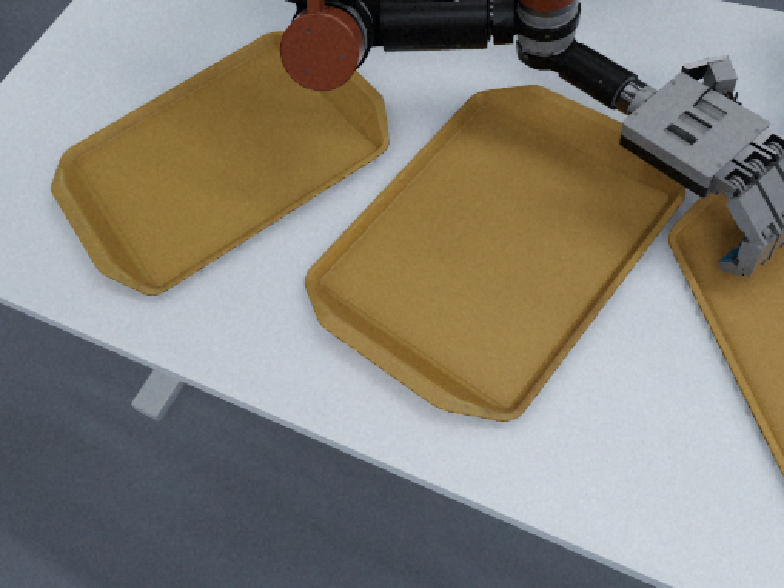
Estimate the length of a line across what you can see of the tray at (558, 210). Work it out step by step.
True span ~ 31.2 cm
Edge pixels: (400, 171), (595, 318)
Apparent span = sqrt((595 - 400)**2 + (318 - 171)**2) = 244 px
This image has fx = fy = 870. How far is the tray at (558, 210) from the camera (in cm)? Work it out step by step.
Depth = focal length * true span / apparent span = 870 * 31.2 / 244 = 111.2 cm
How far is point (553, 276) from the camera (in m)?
1.021
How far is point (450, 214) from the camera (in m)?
1.096
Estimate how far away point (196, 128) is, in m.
1.256
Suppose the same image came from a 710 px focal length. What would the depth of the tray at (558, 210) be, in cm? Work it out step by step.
Depth = focal length * true span / apparent span = 710 * 31.2 / 244 = 90.8 cm
